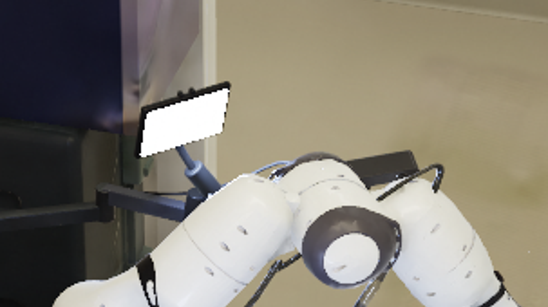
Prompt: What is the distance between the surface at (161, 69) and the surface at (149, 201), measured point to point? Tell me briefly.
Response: Roughly 0.48 m.

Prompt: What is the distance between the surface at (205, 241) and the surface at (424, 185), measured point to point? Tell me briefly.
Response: Roughly 0.28 m.

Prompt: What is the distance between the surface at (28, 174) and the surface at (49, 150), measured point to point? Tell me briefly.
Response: Roughly 0.06 m.

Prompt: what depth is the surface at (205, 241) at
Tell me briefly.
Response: Approximately 3.15 m.

